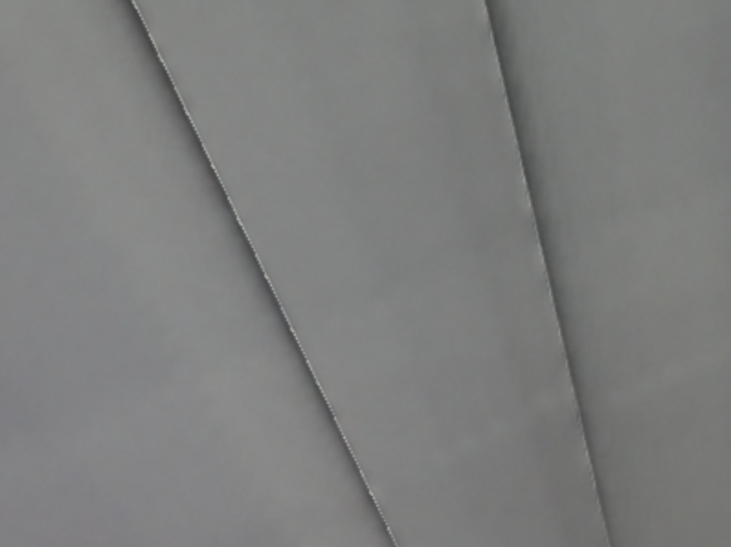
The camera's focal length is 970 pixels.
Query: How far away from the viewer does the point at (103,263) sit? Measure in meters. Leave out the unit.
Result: 0.369
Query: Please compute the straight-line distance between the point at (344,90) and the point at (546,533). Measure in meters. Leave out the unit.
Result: 0.269
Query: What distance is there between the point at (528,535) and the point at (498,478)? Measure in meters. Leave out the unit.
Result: 0.050
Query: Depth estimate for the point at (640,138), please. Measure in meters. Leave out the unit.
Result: 0.326
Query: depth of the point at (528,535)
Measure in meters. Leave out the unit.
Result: 0.478
